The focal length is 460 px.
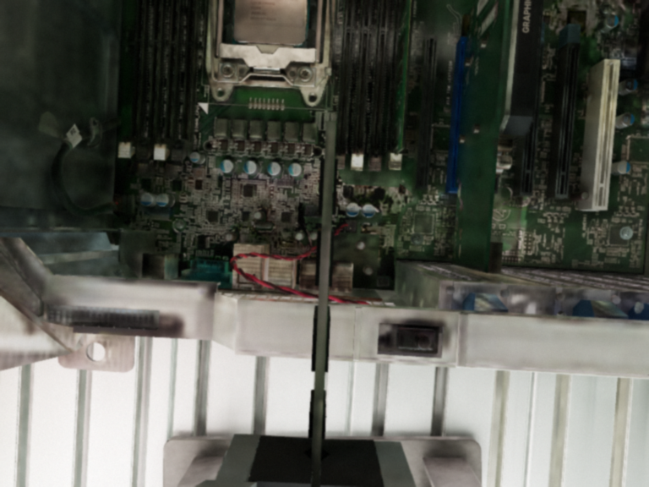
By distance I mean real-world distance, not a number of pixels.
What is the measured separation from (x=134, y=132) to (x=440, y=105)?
18.6cm

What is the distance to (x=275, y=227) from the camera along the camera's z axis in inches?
11.12

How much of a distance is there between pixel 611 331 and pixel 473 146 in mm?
131

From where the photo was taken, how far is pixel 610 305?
0.529ft

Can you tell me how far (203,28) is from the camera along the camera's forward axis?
0.280m

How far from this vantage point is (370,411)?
0.306m

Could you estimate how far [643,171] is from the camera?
277 mm

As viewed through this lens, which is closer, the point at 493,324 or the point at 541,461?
the point at 493,324

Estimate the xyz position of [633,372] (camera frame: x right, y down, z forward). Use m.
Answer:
(0.088, 0.037, 0.131)

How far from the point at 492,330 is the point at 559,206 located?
0.593 ft

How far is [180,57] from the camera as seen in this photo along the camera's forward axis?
28.0 cm

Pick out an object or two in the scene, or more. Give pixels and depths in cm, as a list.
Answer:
- green memory module (330, 134): 7.2 cm
- graphics card (511, 69): 20.7 cm

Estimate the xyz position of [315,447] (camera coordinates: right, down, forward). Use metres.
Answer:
(-0.001, 0.034, 0.076)

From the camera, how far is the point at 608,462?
0.304 meters

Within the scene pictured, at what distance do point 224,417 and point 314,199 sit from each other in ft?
0.518

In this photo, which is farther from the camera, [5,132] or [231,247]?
[231,247]

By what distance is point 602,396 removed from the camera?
303 millimetres
